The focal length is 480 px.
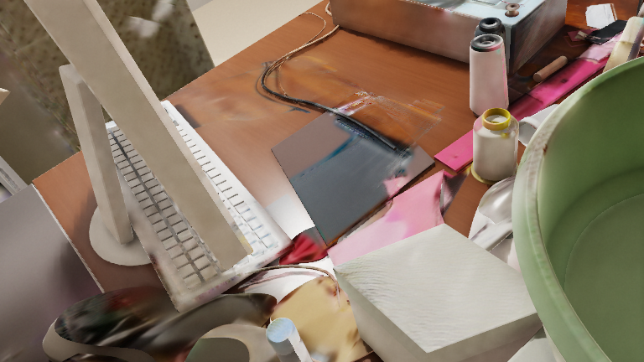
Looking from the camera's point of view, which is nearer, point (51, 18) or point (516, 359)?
point (51, 18)

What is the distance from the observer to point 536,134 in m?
0.320

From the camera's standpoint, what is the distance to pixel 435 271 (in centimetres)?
38.0

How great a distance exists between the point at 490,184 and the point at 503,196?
0.213 ft

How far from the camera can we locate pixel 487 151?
57.4 cm

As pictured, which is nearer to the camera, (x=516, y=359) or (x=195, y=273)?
(x=516, y=359)

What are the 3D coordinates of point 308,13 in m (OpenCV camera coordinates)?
(-0.030, -0.359, 1.037)

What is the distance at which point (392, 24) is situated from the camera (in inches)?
34.21

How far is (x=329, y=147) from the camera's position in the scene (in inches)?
28.22

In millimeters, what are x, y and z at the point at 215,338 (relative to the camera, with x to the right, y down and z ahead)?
(-99, 146, 448)

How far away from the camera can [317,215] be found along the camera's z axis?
627mm

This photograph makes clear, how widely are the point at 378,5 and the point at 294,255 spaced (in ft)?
1.656

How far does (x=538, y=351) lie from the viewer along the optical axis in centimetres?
33.0

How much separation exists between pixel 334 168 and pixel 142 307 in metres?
0.307

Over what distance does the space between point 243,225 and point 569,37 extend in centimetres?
60.3

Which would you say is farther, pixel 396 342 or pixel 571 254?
pixel 396 342

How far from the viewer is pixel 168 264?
23.51 inches
